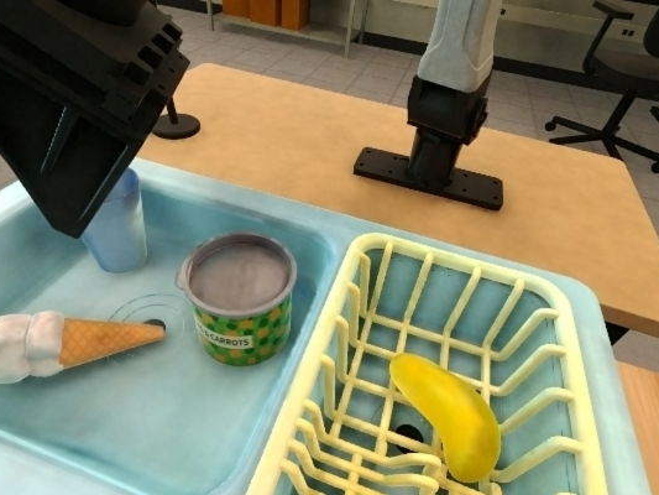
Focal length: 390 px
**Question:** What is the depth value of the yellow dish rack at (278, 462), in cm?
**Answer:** 14.7 cm.

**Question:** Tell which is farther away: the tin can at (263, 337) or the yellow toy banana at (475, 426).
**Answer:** The tin can.

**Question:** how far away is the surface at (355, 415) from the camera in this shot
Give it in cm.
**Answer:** 22.8 cm.

